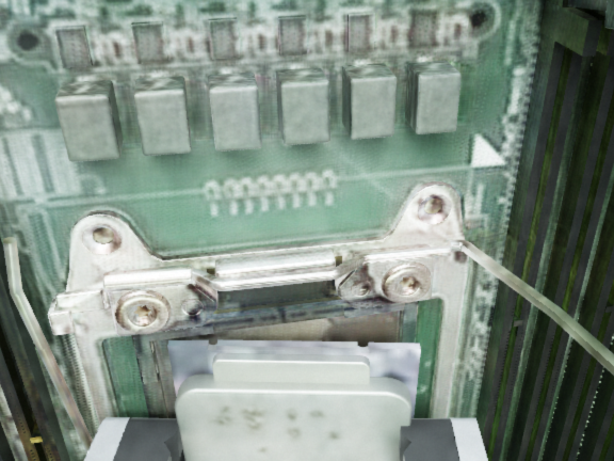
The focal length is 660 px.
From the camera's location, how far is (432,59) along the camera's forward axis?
4.09 inches

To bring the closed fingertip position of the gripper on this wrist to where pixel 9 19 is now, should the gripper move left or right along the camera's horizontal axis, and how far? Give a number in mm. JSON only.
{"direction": "left", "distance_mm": 37}

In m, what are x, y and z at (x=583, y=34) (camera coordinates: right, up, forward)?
(0.040, 0.028, 0.093)

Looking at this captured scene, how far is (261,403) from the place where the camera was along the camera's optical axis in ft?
0.390

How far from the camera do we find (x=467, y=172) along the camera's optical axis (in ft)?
0.381

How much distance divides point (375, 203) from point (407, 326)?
27mm

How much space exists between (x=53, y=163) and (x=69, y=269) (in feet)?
0.065

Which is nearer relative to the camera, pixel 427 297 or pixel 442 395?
pixel 427 297

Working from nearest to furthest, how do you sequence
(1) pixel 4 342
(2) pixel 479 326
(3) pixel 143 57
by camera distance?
1. (3) pixel 143 57
2. (1) pixel 4 342
3. (2) pixel 479 326

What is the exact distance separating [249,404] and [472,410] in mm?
58

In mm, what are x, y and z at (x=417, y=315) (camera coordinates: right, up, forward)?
(22, -17, 132)

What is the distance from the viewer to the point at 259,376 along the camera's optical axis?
0.388 feet

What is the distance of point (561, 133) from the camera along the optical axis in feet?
0.361

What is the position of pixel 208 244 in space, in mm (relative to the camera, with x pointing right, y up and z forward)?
(-17, -2, 115)

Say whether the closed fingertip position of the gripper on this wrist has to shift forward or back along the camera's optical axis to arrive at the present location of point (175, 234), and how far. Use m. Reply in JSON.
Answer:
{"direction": "back", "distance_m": 0.018}

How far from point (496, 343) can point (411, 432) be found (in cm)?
2.9

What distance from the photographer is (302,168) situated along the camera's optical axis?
110 mm

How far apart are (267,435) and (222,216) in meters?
0.043

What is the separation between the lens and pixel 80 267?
0.112 meters

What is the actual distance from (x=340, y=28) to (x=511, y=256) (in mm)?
55

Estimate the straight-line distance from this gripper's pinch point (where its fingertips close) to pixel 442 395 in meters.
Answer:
0.035

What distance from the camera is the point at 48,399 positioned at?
0.413 ft

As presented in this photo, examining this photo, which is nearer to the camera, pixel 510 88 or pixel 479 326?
pixel 510 88

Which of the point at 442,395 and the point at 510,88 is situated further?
the point at 442,395

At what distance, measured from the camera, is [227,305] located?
0.396ft

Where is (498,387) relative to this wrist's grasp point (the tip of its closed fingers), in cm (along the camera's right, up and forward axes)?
(4.4, 0.7, 1.1)

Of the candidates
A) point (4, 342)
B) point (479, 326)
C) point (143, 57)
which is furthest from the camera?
point (479, 326)
